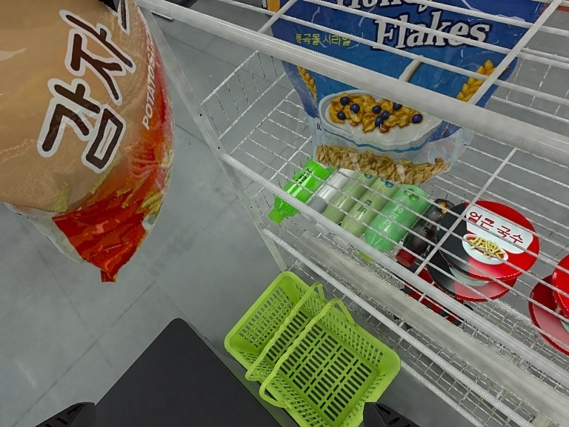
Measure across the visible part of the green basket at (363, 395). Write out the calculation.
True size ≈ 25.4 cm
Edges: (272, 403), (349, 314)
Apparent size = sqrt((349 - 272)^2 + (403 - 314)^2) = 118 px
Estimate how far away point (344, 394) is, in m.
0.946
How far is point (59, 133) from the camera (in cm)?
12.6
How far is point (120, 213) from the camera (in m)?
0.198
